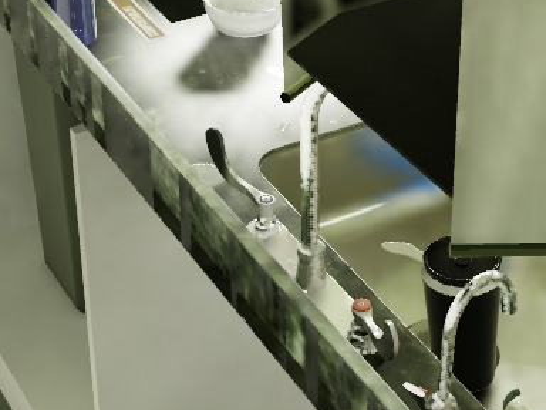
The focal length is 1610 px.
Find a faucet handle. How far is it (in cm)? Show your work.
Pixel: (215, 153)
Opposite edges: (204, 134), (271, 215)
Apparent span = sqrt((271 - 204)^2 + (215 - 134)^2) = 105 px
Actual span ≈ 12.1 cm
Distance from the camera = focal length * actual span / apparent span = 1610 * 12.1 / 105 = 185.5 cm
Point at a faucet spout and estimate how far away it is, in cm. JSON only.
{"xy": [309, 208], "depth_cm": 162.2}
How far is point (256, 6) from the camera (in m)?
2.224
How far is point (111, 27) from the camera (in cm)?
220.5
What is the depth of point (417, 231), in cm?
202.6
